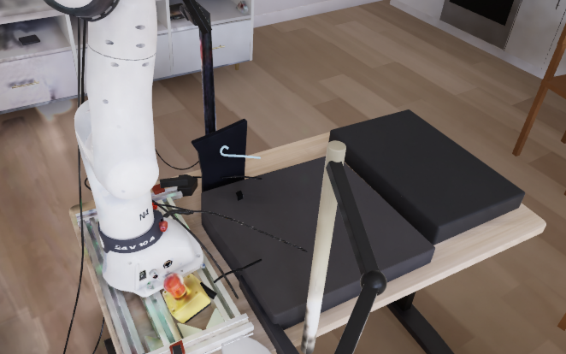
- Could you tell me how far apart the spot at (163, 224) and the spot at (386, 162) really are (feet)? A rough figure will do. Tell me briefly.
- It's about 2 ft.
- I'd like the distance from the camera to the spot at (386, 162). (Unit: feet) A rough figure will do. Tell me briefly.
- That's 5 ft.
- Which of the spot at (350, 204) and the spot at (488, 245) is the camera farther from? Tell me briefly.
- The spot at (488, 245), by depth.
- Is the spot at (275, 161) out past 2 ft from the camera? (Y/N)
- Y
